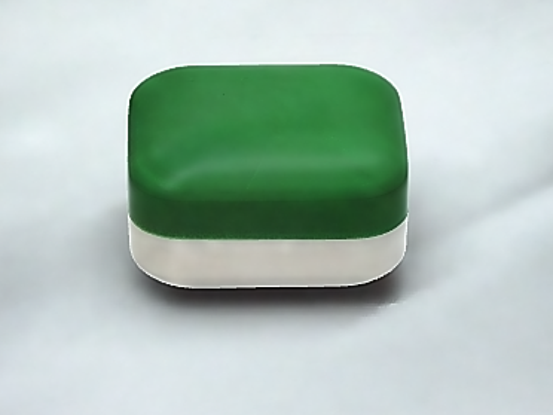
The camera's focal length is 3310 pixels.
the surface at (217,5) observed depth (cm): 139
the surface at (254,206) range from camera (cm): 118
the surface at (474,122) distance to camera (cm): 132
